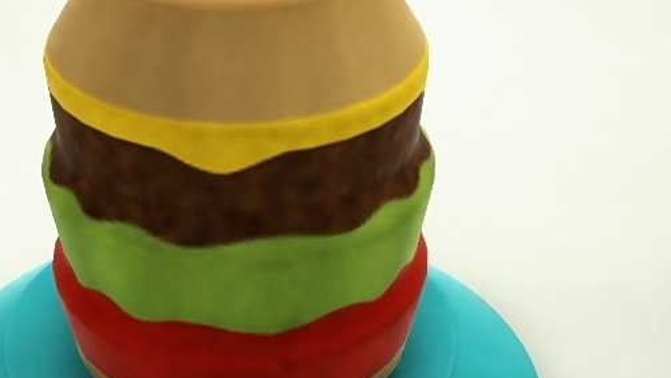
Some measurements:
- By what amount is the point at (418, 327) deeper than the toy burger at (173, 168)? (Unit: cm) Roughly is fine.
= 4
- which is deeper the point at (553, 377) or the point at (548, 207)
= point at (548, 207)
- If I'm looking through this camera, how far away is the point at (118, 58)? (Unit: cm) Roughly is fine.
= 14
